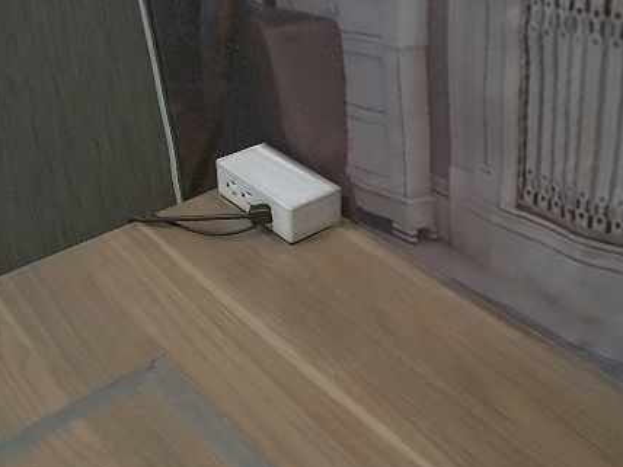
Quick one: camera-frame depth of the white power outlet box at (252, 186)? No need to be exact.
79 cm
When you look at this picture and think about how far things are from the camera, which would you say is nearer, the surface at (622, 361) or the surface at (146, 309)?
the surface at (622, 361)
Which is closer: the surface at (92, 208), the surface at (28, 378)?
the surface at (28, 378)
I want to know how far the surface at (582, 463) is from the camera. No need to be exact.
54 cm
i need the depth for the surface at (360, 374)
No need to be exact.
62 cm
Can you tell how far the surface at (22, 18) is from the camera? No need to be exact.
178 cm
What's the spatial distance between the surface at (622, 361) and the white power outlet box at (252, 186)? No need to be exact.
40 cm
